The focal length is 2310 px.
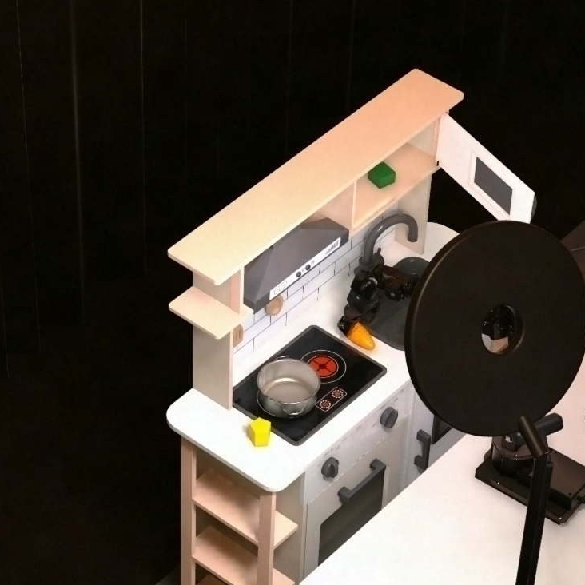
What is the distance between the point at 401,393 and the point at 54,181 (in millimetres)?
1008

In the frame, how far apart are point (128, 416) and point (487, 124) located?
1.373m

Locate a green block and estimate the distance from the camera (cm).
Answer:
(382,180), 443.8 cm

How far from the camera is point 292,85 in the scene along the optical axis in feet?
18.588

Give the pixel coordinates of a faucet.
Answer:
(375,232)

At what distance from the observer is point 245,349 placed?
4.460m

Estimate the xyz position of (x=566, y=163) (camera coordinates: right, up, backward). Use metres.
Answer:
(0.687, 0.324, -5.809)

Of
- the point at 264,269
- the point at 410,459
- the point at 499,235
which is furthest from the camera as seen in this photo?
the point at 410,459

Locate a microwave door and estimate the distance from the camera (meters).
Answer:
(471,162), 4.400 meters

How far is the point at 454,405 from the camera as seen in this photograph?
3217 millimetres

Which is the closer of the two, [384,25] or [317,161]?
[317,161]

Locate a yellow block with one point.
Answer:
(264, 437)

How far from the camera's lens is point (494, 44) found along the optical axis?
231.71 inches

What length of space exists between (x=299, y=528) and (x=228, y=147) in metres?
1.386

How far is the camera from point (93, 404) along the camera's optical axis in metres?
5.133

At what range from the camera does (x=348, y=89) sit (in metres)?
5.729

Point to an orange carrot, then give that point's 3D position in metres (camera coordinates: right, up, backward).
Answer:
(366, 340), at (0.143, -0.094, -4.483)

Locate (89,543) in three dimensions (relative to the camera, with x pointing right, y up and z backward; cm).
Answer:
(-42.3, -52.5, -483.5)

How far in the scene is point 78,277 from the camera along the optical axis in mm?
5229

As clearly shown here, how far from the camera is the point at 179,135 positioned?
529.8 centimetres

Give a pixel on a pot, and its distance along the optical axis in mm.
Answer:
(276, 390), 4406 mm

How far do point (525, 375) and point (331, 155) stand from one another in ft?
3.712

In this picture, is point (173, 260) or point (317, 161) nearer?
point (317, 161)
